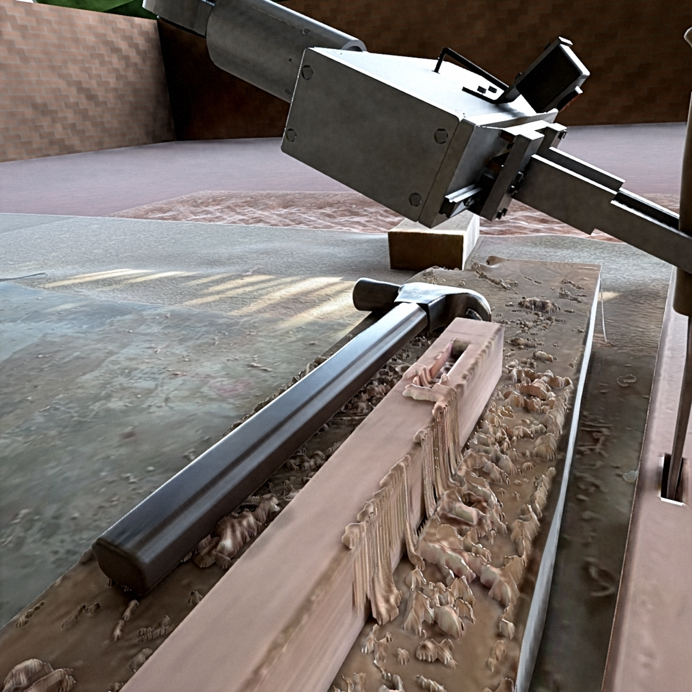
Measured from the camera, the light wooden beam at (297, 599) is 15.3 cm away.
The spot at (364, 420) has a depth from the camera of 23.7 cm.
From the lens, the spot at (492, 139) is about 23.0 cm away.
